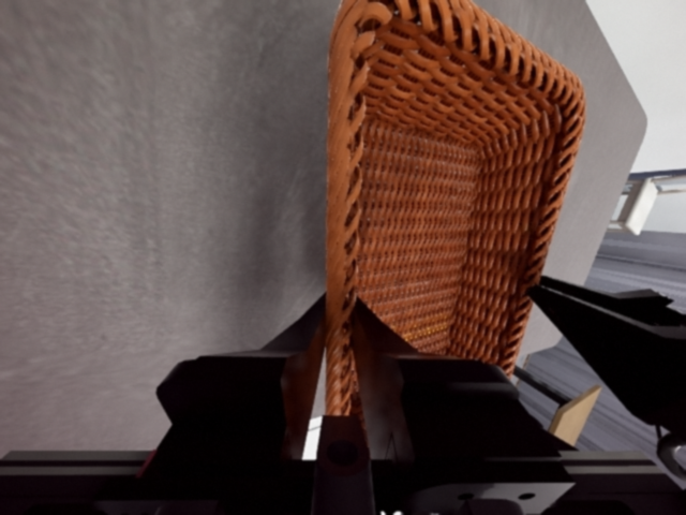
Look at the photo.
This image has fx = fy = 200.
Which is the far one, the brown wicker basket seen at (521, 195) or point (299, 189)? point (299, 189)
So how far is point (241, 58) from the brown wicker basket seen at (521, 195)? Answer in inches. 11.0 inches
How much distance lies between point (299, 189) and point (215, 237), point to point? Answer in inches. 4.1 inches
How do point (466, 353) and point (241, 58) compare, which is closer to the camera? point (241, 58)
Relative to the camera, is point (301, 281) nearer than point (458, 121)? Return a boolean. false
